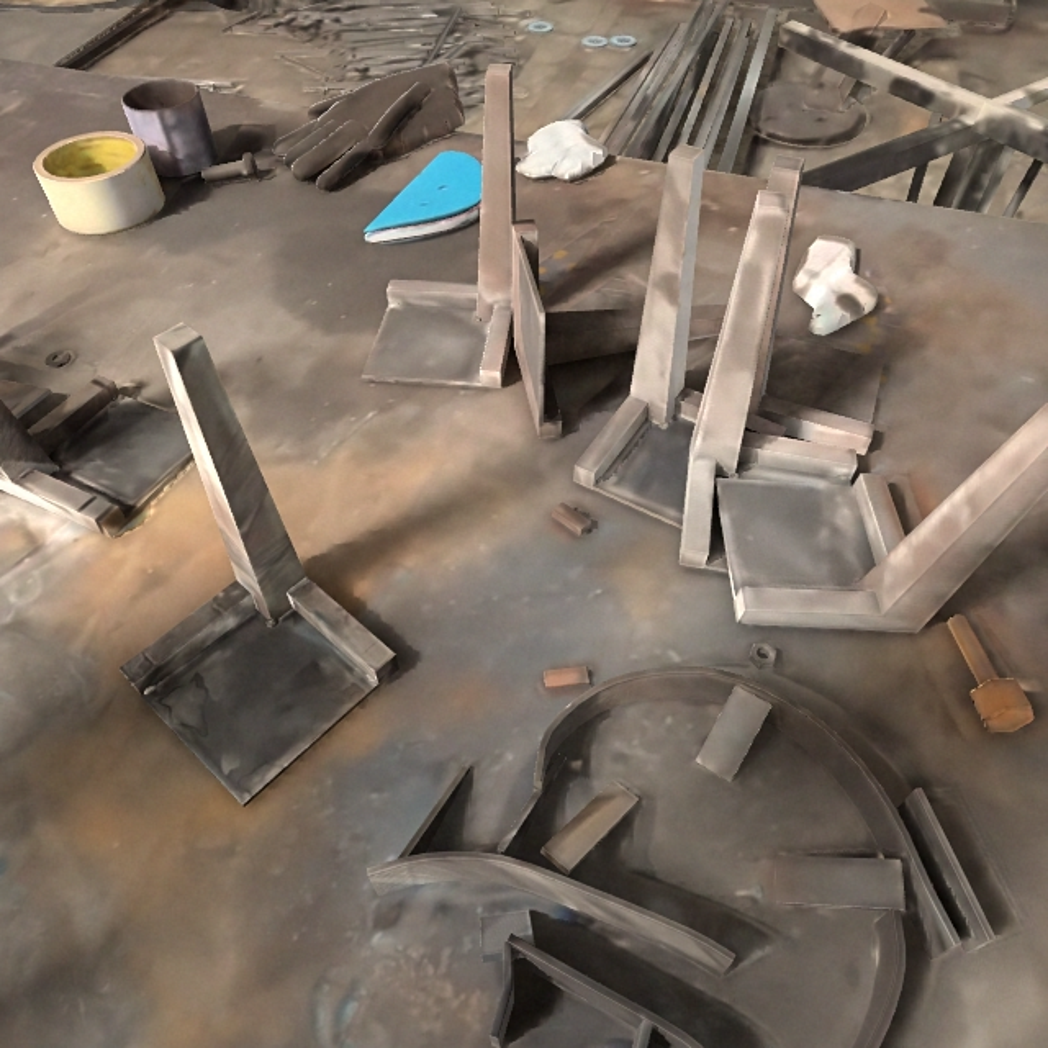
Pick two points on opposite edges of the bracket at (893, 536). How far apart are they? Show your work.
Real span ≈ 16.8 cm
Endpoints: (730, 574), (1034, 505)
Span in the image = √((1034 − 730)² + (574 − 505)²) = 312 px
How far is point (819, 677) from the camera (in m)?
0.476
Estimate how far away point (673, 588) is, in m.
0.517
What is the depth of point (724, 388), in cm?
51.4
